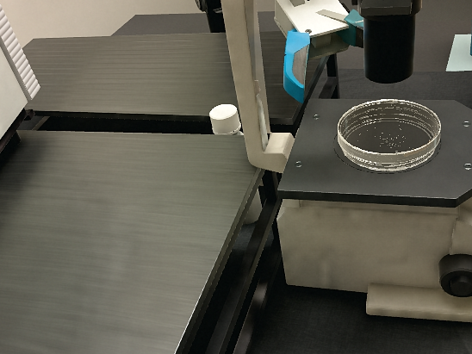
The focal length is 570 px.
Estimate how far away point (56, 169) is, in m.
0.701
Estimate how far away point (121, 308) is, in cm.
50.4
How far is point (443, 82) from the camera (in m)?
1.019
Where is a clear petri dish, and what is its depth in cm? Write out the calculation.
Location: (366, 125)
Edges: (337, 131), (440, 131)
Size in the image = 440 - 337 = 103 px
Actual size: about 9.9 cm
Depth = focal length * actual size / size in the image = 570 * 9.9 / 103 = 54.8 cm
